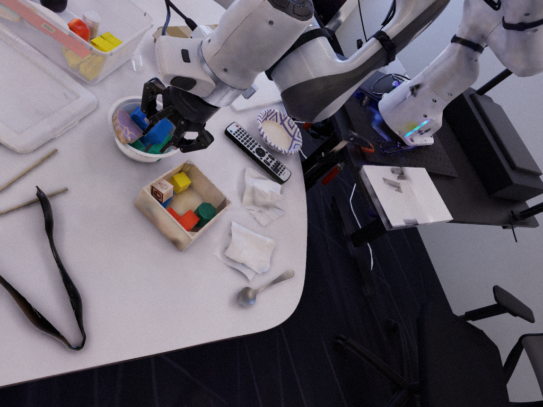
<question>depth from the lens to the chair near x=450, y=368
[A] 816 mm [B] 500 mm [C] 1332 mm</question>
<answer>[C] 1332 mm</answer>
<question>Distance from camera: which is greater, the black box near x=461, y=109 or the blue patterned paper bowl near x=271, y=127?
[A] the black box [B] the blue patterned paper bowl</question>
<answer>[A] the black box</answer>
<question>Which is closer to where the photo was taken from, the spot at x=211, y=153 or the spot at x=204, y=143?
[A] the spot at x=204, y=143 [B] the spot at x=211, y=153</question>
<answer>[A] the spot at x=204, y=143</answer>
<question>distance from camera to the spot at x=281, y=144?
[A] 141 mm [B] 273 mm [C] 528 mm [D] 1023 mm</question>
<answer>[D] 1023 mm</answer>
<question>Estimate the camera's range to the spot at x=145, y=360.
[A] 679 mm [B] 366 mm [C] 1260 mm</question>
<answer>[C] 1260 mm</answer>
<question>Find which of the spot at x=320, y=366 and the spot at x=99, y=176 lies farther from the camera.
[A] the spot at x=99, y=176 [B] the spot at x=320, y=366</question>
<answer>[B] the spot at x=320, y=366</answer>
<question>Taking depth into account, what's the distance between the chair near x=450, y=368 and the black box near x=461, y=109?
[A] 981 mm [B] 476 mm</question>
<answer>[A] 981 mm</answer>
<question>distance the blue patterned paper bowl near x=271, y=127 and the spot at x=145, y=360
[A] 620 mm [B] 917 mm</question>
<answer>[B] 917 mm</answer>
